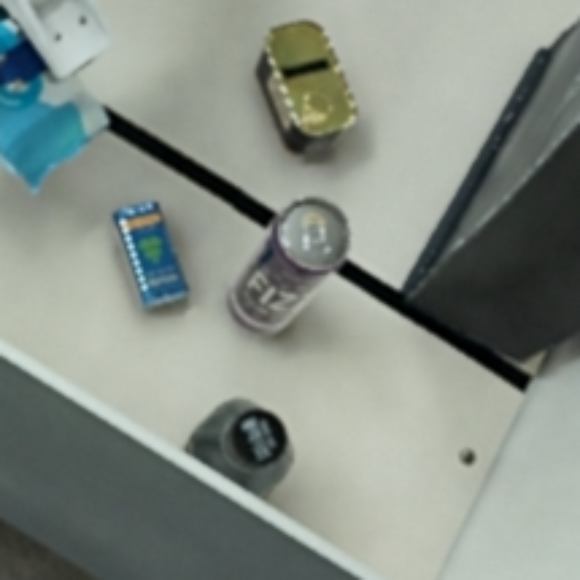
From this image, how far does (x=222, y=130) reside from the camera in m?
0.97

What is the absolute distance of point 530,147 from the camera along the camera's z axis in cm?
84.9

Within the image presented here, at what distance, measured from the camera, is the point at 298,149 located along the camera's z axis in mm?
966

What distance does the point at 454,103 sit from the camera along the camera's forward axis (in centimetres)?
104.3

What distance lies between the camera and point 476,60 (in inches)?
41.88

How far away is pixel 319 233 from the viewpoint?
790 mm

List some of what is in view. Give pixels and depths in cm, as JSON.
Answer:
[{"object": "slim purple drink can", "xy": [254, 306], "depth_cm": 86.5}, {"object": "blue box", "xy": [144, 257], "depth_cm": 89.0}, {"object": "meat can", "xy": [298, 114], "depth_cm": 93.9}]
